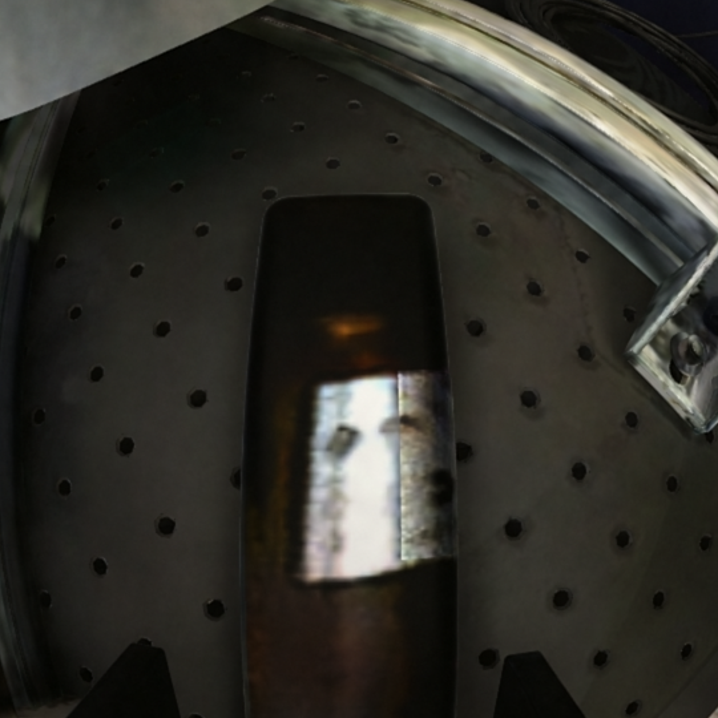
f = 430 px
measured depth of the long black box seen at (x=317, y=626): 6.9cm
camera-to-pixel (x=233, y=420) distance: 11.1cm
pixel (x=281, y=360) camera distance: 8.7cm
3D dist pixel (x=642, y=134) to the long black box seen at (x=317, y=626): 15.8cm
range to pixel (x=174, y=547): 9.9cm
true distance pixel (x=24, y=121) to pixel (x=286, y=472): 16.9cm
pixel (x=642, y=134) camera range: 10.3cm
